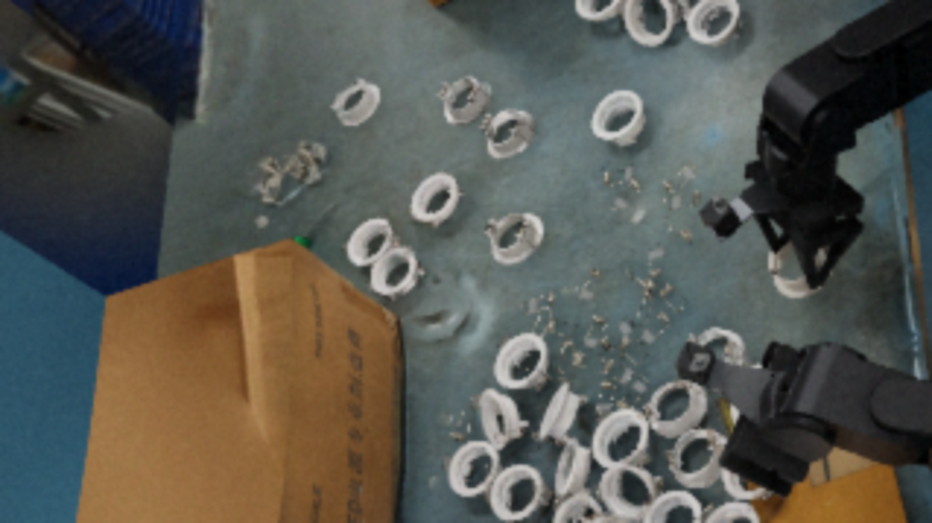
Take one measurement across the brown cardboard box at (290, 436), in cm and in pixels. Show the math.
Physical span ≈ 32.3 cm
Endpoints: (90, 430), (405, 440)
Span in pixels = √((405 - 90)² + (440 - 430)²) = 315 px
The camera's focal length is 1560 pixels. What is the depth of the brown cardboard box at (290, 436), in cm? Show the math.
Depth = focal length · physical span / span in pixels = 1560 · 32.3 / 315 = 160.0 cm
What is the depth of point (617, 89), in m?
1.750
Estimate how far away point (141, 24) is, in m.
2.169
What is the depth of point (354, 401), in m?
1.616
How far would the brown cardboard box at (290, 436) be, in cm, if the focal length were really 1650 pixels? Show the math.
Depth = focal length · physical span / span in pixels = 1650 · 32.3 / 315 = 169.2 cm
